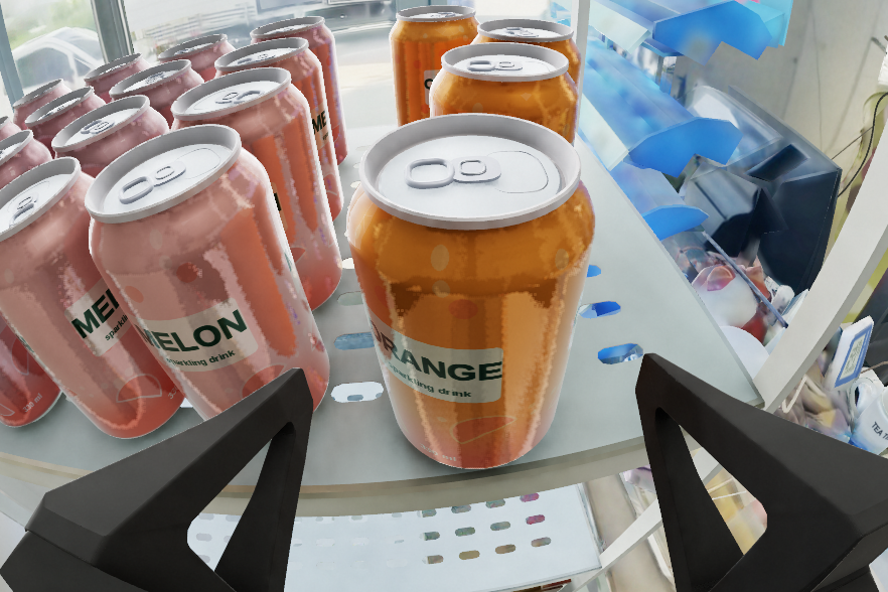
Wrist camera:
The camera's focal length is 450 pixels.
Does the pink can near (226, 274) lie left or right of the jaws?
Left

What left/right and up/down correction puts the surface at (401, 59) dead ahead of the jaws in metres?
0.046 m to the left / 0.068 m up

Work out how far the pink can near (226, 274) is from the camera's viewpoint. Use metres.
0.109 m

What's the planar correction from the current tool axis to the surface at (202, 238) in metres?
0.069 m to the left / 0.039 m up

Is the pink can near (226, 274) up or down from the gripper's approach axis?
Up

